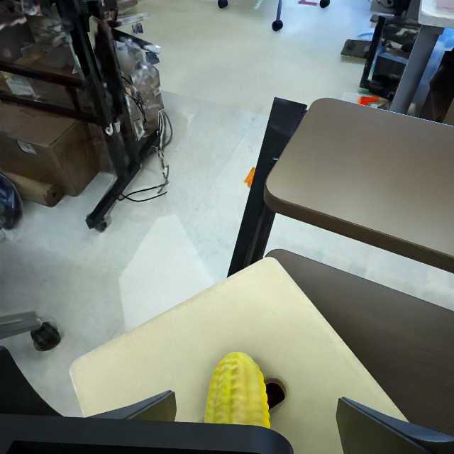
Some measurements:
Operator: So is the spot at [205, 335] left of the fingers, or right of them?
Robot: left
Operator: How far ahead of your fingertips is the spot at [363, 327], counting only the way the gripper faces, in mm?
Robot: roughly 174mm
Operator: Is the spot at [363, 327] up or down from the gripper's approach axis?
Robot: down
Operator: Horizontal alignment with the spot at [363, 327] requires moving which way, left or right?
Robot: right
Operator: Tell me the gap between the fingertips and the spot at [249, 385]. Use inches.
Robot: roughly 1.3in
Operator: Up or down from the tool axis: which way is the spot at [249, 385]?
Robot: down
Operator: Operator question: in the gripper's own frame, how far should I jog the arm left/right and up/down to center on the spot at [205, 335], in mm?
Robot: 29mm to the left; 31mm down
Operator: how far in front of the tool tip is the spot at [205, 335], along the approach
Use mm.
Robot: roughly 70mm
